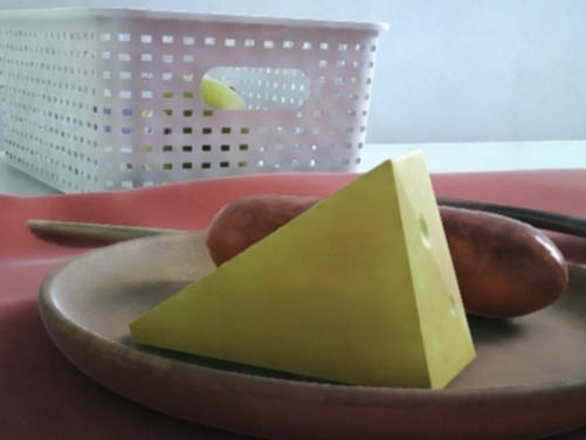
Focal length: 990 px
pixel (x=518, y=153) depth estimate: 29.9 inches.
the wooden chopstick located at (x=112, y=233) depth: 13.8 inches.
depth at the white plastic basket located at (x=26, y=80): 20.3 inches.
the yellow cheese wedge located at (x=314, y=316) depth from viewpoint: 7.9 inches.
